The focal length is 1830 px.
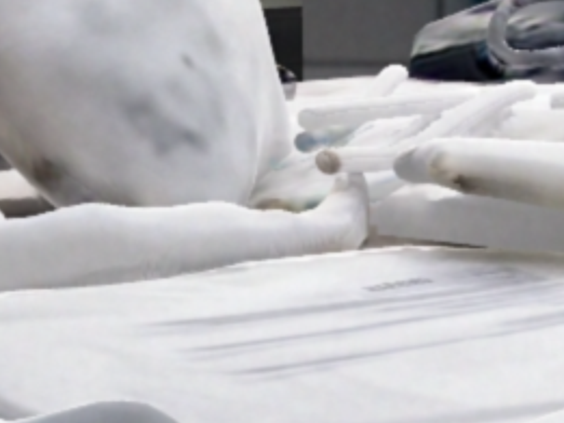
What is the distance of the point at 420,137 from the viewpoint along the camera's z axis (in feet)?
3.517

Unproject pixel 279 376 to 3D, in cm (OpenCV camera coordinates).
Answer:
(-0.1, 6.2, 69.1)

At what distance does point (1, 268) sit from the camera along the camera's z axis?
0.814 m

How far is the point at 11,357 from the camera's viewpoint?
0.699 meters

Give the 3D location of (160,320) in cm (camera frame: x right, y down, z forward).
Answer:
(-5.1, 4.6, 77.1)

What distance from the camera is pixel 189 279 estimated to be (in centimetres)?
84.2

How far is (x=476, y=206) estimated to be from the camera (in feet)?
3.324

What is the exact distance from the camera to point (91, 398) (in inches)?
25.53

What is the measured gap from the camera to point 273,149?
1.166m

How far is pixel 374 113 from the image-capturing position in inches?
44.66

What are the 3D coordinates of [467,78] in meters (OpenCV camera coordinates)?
(0.205, -0.147, 2.029)

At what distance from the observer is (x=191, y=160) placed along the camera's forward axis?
1.024m
